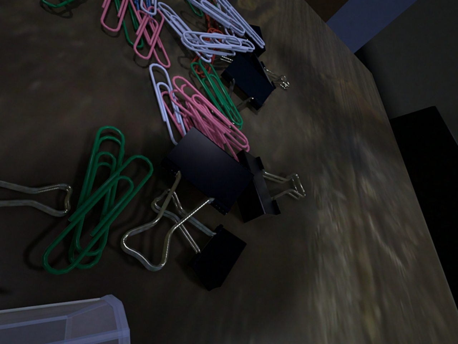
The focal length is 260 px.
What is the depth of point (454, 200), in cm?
61.2
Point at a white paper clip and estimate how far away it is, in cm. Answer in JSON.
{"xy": [246, 25], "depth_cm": 19.2}
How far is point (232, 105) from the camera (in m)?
0.14
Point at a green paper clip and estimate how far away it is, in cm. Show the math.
Location: (72, 266)
Endpoints: (83, 203), (109, 225)
Apparent size = √((109 − 83)² + (225 − 203)²) = 34 px
Real size ≈ 1.0 cm
Distance from the camera = focal length × real size / apparent size = 260 × 1.0 / 34 = 7.6 cm
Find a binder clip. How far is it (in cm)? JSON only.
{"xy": [43, 206], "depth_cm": 7.3}
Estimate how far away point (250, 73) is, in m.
0.17
